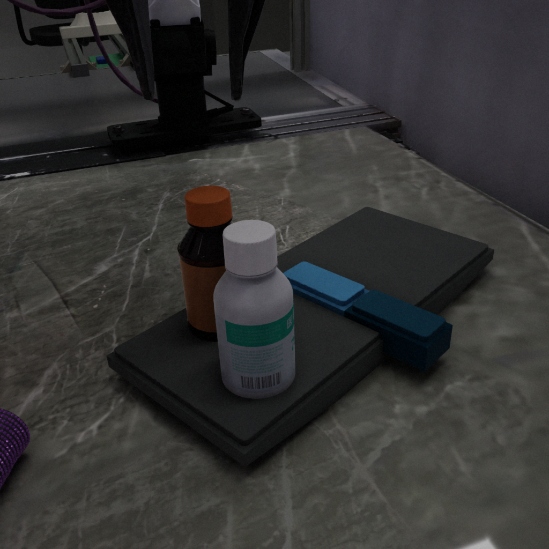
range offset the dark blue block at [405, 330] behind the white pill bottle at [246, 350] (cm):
5.4
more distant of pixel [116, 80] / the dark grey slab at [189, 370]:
pixel [116, 80]
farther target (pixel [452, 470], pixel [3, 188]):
pixel [3, 188]
